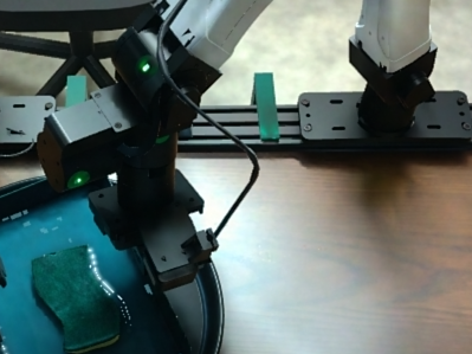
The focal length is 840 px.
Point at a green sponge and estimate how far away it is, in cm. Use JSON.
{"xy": [99, 315], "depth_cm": 87.7}
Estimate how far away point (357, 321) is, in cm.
92.1
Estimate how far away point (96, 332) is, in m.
0.869
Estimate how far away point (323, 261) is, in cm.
95.6
